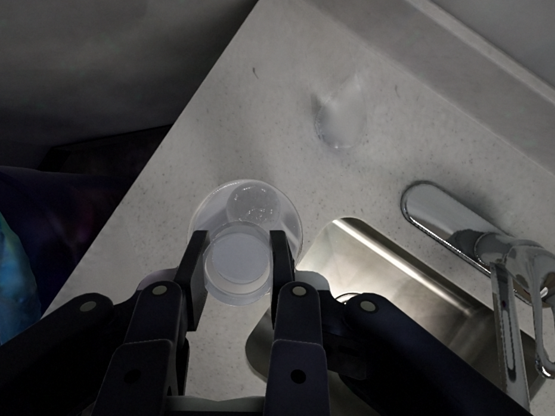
How far is the chrome tap lever handle at (549, 277) in front of your fingers, counting only the gripper's forward direction?
About 13.6 cm

Tell me the along-axis distance from the gripper's tips to the chrome tap at (520, 393).
About 8.2 cm

What planar nudge makes the fingers point straight at the chrome tap lever handle at (549, 277)?
30.8 cm right, then 11.7 cm down

